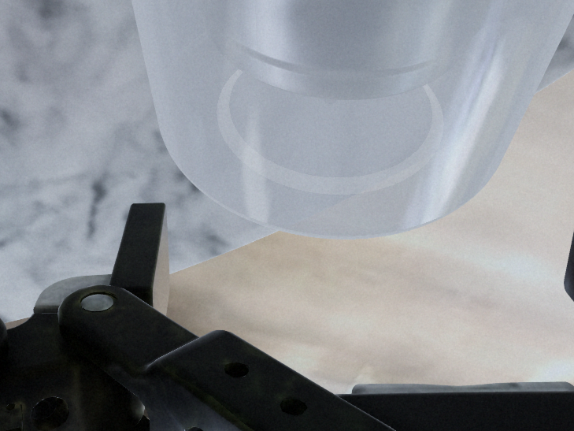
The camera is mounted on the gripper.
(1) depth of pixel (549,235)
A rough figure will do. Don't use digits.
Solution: one hundred forty-two centimetres
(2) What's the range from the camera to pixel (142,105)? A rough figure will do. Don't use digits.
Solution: twenty-four centimetres
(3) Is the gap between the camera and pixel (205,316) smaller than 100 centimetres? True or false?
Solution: false
